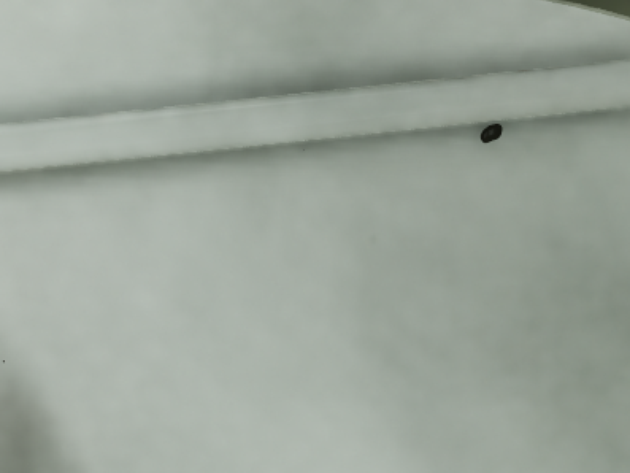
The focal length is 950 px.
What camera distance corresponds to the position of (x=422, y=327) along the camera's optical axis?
0.977ft

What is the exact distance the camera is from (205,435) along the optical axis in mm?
302

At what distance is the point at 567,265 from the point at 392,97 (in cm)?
8.5

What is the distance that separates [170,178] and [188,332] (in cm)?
4.9

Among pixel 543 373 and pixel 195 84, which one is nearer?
pixel 195 84

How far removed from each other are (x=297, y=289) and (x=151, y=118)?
73mm

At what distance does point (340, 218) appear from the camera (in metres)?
0.287

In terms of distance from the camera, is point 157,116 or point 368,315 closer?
point 157,116

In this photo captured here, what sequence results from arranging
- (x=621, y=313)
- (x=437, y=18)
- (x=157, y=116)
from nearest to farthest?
(x=157, y=116)
(x=437, y=18)
(x=621, y=313)

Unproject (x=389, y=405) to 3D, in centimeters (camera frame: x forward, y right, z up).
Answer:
(30.4, 2.4, -5.5)

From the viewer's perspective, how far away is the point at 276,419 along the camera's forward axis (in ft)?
0.992

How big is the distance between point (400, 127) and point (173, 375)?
107mm

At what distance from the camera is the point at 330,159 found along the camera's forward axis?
0.283 m

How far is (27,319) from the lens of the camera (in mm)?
289

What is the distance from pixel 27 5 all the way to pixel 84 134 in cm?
4.9

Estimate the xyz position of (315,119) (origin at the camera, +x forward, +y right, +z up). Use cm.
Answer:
(25.4, 0.0, 3.1)

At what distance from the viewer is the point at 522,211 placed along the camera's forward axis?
0.290 m

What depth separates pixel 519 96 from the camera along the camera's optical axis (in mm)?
256

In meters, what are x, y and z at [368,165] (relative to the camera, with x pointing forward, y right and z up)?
(0.284, 0.016, 0.021)

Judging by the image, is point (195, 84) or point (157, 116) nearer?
point (157, 116)

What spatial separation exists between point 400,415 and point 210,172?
0.099 metres

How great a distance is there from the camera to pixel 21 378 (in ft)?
0.964

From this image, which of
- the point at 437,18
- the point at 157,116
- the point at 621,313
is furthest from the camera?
the point at 621,313
